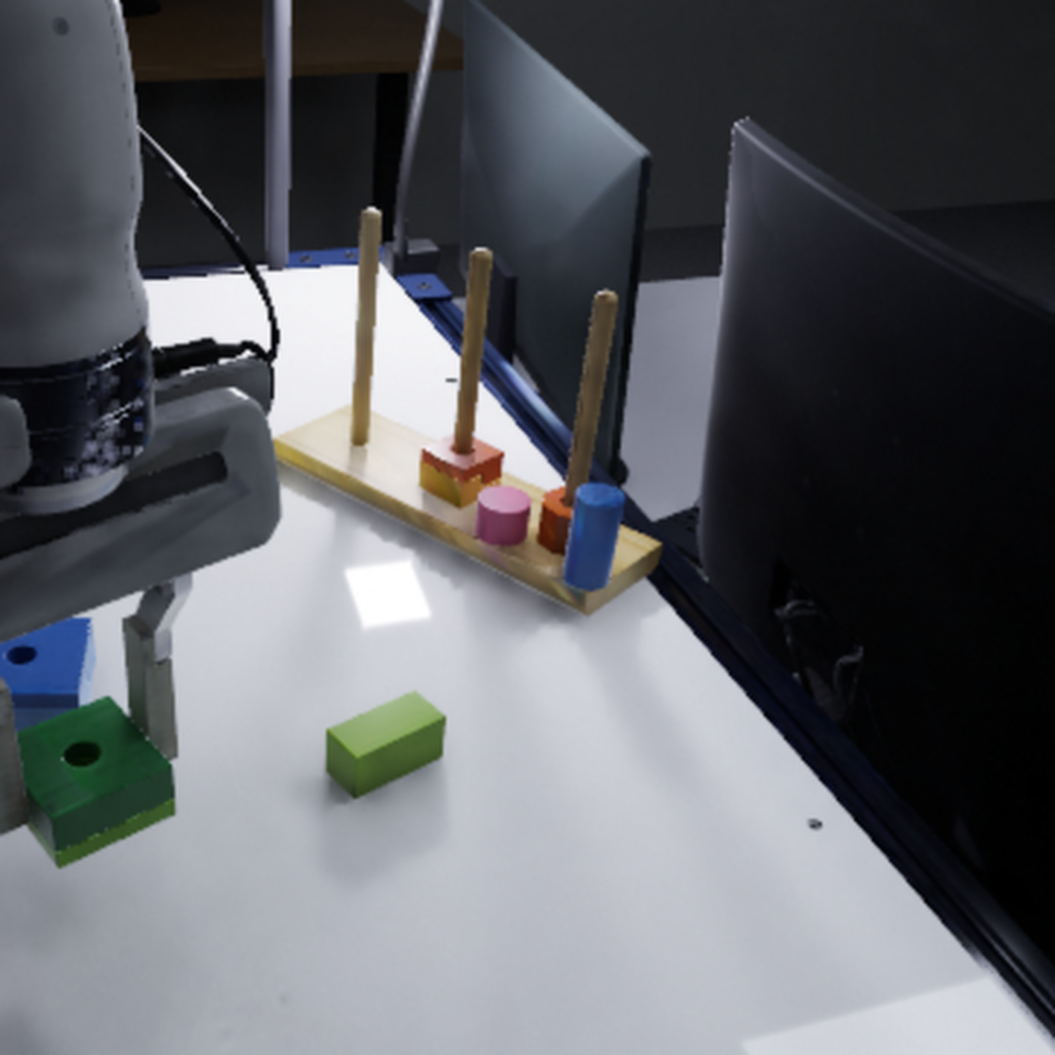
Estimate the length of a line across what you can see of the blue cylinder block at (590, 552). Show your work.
True span ≈ 6.6 cm
Endpoints: (584, 590), (602, 483)
Span in pixels = √((602 − 584)² + (590 − 483)²) = 109 px
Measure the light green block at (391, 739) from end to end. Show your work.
True span ≈ 7.0 cm
Endpoints: (325, 772), (445, 714)
Span in pixels = √((445 − 325)² + (772 − 714)²) = 133 px
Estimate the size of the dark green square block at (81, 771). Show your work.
True span ≈ 6.1 cm
Endpoints: (26, 797), (151, 740)
Span in pixels = √((151 − 26)² + (797 − 740)²) = 137 px
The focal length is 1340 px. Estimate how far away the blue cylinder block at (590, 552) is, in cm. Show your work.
Depth = focal length × true span / span in pixels = 1340 × 6.6 / 109 = 81.1 cm
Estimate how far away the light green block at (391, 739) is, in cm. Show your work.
Depth = focal length × true span / span in pixels = 1340 × 7.0 / 133 = 70.5 cm
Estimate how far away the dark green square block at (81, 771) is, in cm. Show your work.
Depth = focal length × true span / span in pixels = 1340 × 6.1 / 137 = 59.7 cm
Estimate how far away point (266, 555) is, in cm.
87.7
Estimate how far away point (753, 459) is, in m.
0.981
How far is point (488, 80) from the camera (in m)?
1.410
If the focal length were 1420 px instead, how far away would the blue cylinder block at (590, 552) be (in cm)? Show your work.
Depth = focal length × true span / span in pixels = 1420 × 6.6 / 109 = 86.0 cm
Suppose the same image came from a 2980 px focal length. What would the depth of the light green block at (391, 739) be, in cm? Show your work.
Depth = focal length × true span / span in pixels = 2980 × 7.0 / 133 = 156.8 cm
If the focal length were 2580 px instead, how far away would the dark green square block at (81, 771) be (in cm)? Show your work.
Depth = focal length × true span / span in pixels = 2580 × 6.1 / 137 = 114.9 cm
